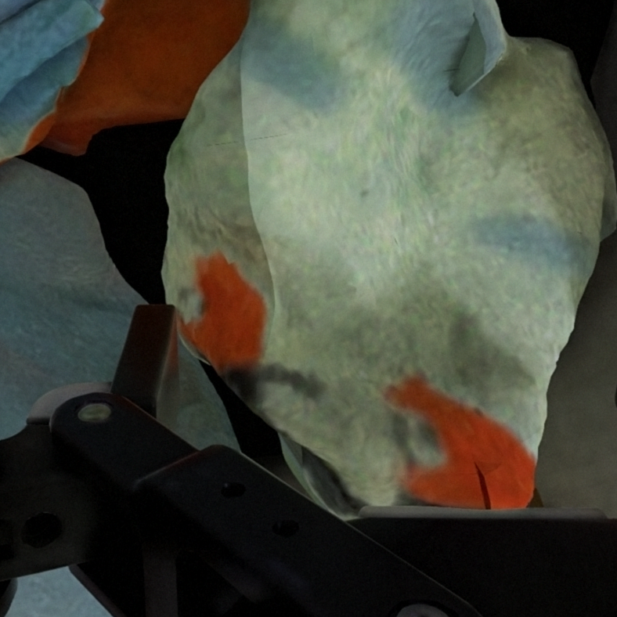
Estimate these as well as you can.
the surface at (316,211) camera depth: 16.5cm
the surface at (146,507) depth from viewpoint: 9.4cm
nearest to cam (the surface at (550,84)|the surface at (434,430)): the surface at (434,430)
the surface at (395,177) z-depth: 17.7cm
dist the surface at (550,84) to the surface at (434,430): 9.0cm
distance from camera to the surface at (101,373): 23.3cm
